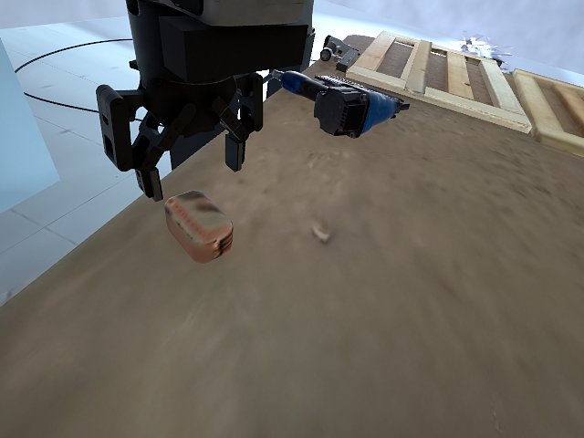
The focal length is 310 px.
Q: Quick one: the spot at pixel [154, 49] nearer the lens than the rounded rectangular block near [188, 219]? Yes or no?
A: yes
Q: how much deeper in the frame is the light wooden strip near [421, 62] than the spot at pixel [245, 103]
Tell me briefly.
A: By about 797 millimeters.
Q: which is nearer, the spot at pixel [140, 150] or the spot at pixel [179, 67]
Answer in a sentence.
A: The spot at pixel [179, 67] is nearer the lens.
